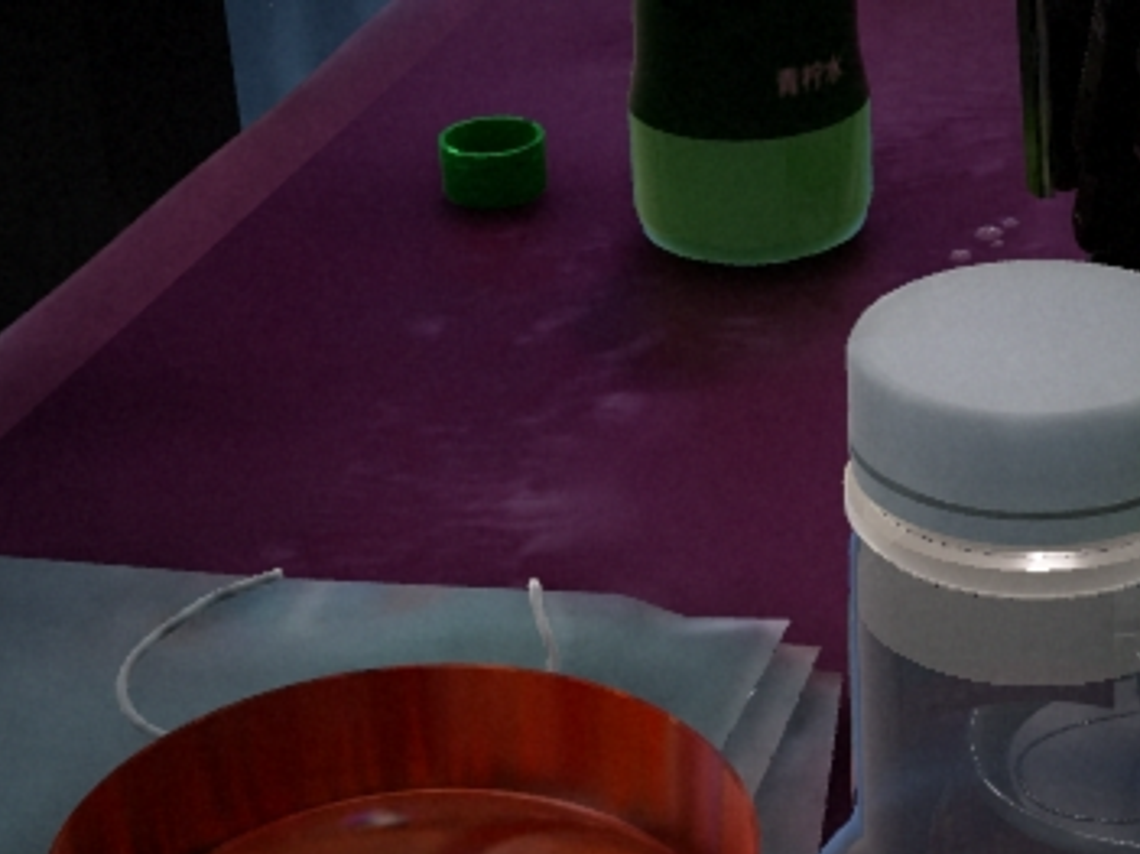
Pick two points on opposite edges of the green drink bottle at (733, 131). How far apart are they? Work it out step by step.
True span: about 6.3 cm
Edges: (630, 131), (870, 131)
Span in the image = 870 - 630 = 240 px
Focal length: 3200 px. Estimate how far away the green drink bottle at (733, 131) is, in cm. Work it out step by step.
Distance = focal length * true span / span in the image = 3200 * 6.3 / 240 = 84.0 cm
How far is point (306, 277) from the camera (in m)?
0.852
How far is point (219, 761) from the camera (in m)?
0.579
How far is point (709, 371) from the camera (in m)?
0.791
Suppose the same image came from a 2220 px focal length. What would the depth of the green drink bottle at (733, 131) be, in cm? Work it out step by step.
Distance = focal length * true span / span in the image = 2220 * 6.3 / 240 = 58.3 cm
